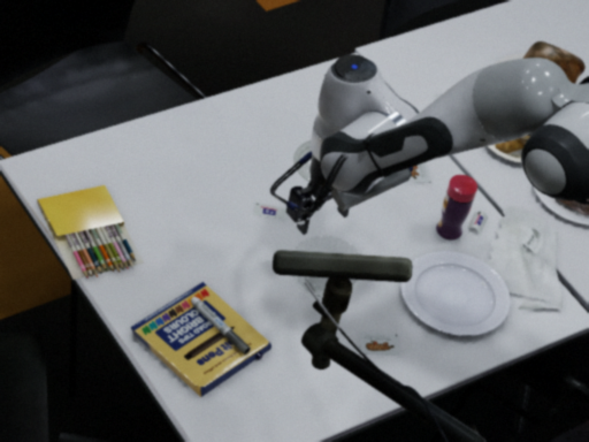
How far does the camera sit from the empty white plate seen at (458, 296)?
a) 1.45 meters
b) 14.59 meters
c) 3.13 meters
d) 6.76 meters
Answer:
c) 3.13 meters
Is the sweetener packet seen at (535, 242) nearer than 1 meter to the camera or not?
a) No
b) Yes
Answer:
a) No
Please tell me the depth of the white towel seen at (541, 280) as seen from the camera.
a) 11.83 meters
b) 6.14 meters
c) 3.18 meters
d) 1.65 meters
Answer:
c) 3.18 meters
